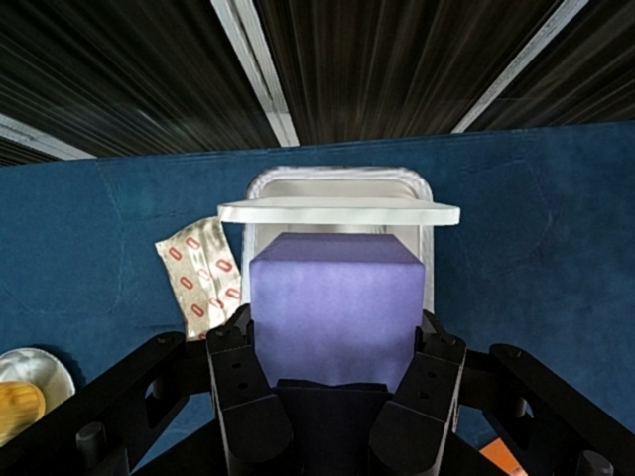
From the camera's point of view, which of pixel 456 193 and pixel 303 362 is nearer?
pixel 303 362

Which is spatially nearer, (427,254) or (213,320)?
(427,254)

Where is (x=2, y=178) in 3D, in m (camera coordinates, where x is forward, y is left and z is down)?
(0.421, 0.449, -0.086)

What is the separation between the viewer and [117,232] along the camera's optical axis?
404 mm

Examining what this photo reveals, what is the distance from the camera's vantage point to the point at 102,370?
1.277 ft

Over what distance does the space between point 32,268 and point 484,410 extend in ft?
1.787

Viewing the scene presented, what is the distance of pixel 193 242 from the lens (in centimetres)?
38.0

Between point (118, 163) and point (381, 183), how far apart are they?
37.3cm

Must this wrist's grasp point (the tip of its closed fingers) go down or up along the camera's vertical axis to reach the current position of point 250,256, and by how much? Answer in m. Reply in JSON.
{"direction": "up", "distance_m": 0.026}

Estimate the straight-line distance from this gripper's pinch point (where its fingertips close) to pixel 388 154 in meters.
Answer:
0.294

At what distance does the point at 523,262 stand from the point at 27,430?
0.439 meters

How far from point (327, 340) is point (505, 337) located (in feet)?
1.113

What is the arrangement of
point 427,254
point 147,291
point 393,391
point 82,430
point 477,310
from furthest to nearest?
point 147,291
point 477,310
point 427,254
point 393,391
point 82,430

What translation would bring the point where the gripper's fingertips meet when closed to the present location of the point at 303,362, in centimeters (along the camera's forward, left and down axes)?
(-2.8, 1.4, 1.2)

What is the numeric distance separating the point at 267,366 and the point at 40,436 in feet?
0.238

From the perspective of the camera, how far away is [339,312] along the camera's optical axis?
11.7 cm

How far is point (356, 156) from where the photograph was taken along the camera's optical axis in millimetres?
391

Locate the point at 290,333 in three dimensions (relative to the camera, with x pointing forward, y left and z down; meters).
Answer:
(0.121, 0.011, 0.039)

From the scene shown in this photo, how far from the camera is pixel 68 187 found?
0.414 meters

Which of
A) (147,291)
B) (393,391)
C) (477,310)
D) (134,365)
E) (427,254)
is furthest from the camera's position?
(147,291)

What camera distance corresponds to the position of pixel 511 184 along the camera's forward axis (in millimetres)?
376

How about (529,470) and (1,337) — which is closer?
(529,470)

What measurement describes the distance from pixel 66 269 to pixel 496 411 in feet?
1.657

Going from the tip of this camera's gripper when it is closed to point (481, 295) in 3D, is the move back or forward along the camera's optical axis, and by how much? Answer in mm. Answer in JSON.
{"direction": "forward", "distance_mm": 216}

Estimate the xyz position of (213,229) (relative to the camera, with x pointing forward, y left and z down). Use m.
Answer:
(0.390, 0.137, -0.011)

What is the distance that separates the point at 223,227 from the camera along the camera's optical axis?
0.395m

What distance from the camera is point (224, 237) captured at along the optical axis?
39.0 centimetres
